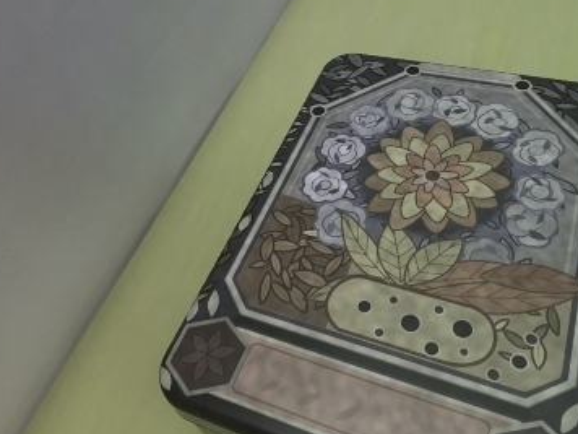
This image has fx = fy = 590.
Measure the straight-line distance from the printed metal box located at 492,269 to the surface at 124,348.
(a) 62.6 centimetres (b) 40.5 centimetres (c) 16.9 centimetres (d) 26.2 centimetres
(c)
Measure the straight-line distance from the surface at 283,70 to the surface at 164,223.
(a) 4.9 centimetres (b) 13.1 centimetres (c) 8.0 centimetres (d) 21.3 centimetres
(b)
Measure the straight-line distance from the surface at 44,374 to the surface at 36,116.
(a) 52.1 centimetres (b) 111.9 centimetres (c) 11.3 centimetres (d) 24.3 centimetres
(c)
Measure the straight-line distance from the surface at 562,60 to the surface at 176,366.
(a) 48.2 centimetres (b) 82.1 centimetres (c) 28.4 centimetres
(c)
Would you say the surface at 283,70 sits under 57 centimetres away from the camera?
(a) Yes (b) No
(a)
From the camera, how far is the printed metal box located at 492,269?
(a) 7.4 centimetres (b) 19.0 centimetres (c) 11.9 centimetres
(b)
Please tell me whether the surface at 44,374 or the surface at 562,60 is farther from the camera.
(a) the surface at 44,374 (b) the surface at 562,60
(b)
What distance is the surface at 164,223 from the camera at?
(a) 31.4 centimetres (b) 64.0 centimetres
(a)
